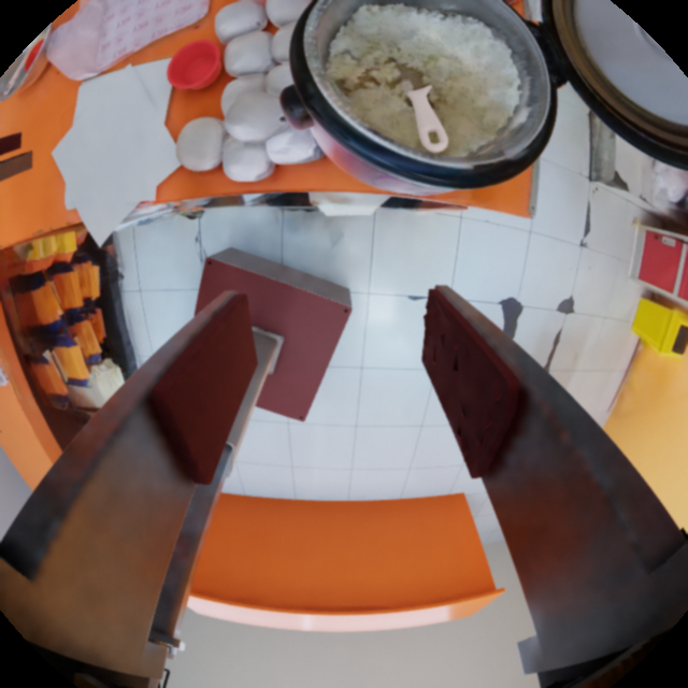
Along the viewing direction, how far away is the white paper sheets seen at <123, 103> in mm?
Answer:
303
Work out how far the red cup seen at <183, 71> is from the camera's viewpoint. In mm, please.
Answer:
289
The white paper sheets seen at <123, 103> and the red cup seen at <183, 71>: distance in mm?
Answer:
135
